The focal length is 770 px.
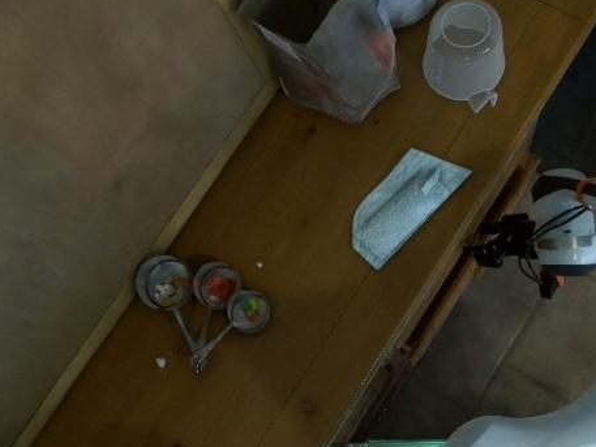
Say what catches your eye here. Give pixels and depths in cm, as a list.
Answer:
- bag (317, 57): 105.9 cm
- light blue towel (401, 205): 118.1 cm
- measuring cups (145, 283): 124.0 cm
- clear plastic measuring jug (457, 28): 113.5 cm

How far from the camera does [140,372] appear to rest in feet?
3.98

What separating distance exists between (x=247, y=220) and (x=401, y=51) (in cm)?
38.0

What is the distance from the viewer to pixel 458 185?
1193mm

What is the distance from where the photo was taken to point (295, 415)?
114.9cm

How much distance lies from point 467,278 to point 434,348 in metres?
0.32

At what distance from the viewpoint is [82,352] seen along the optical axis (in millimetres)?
1203

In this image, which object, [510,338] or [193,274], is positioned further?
[510,338]

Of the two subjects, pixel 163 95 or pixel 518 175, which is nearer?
pixel 163 95

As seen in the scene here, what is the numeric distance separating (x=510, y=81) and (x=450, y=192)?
21.0 centimetres

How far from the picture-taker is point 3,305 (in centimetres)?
99.9

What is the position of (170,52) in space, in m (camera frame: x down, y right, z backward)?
(-0.225, -0.168, -1.023)

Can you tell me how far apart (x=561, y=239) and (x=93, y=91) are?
776 millimetres

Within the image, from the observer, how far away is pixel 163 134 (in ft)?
3.61

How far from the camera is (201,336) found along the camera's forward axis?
1173 millimetres

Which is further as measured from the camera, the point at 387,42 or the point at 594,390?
the point at 387,42

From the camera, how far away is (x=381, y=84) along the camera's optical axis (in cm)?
116.3

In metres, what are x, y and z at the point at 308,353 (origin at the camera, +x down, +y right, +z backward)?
(0.200, 0.016, -1.170)
